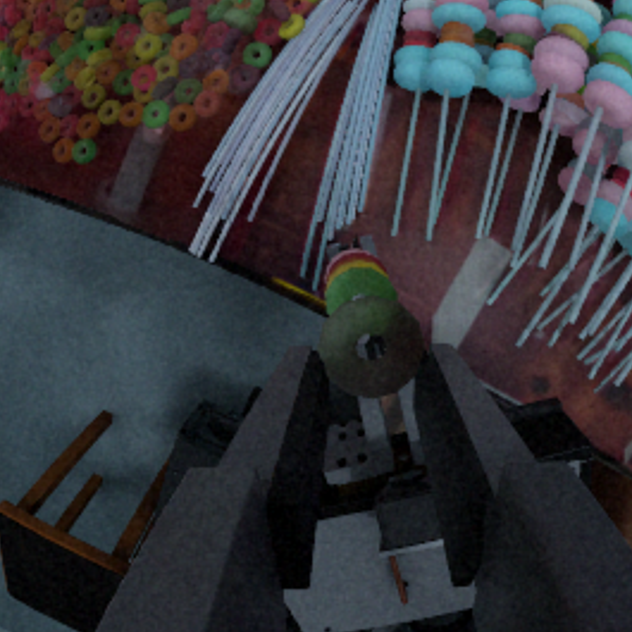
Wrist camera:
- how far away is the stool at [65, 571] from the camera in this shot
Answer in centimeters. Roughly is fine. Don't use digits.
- sixty-three centimetres
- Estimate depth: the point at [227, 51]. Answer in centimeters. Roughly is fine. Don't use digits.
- twenty-three centimetres
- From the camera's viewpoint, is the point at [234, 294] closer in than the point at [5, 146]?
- nope
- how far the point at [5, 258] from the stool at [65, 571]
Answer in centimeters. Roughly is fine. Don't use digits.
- seventy-eight centimetres
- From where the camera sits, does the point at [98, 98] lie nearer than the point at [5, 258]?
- yep
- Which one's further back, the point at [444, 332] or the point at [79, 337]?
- the point at [79, 337]
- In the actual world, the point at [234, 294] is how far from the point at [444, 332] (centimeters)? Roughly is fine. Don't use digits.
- seventy-three centimetres
